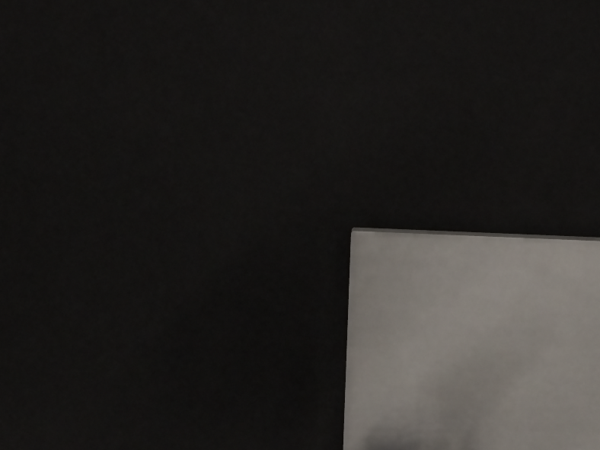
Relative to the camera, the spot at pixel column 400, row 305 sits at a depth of 168 mm.
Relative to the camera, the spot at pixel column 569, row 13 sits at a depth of 158 mm.
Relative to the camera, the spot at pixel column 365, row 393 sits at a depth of 173 mm.
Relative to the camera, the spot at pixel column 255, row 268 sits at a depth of 178 mm.
